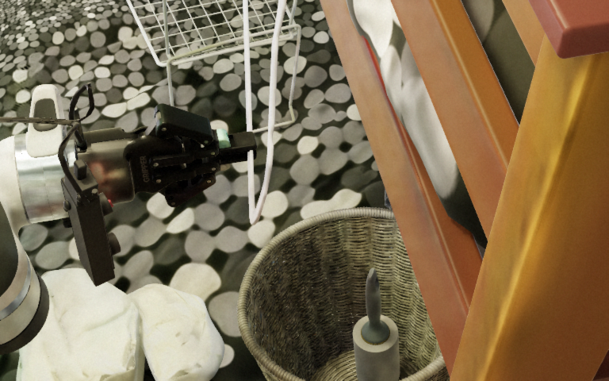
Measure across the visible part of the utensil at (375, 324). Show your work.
Real span ≈ 5.6 cm
Opposite edges: (354, 325), (395, 324)
Span in the image = √((395 - 354)² + (325 - 324)²) = 41 px
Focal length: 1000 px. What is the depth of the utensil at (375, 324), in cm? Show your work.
Distance = focal length · real span / span in the image = 1000 · 5.6 / 41 = 136.6 cm
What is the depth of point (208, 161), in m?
1.008
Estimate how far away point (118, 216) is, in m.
1.582
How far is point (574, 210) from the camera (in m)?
0.451
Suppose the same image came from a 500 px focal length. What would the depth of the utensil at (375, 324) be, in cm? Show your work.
Distance = focal length · real span / span in the image = 500 · 5.6 / 41 = 68.3 cm
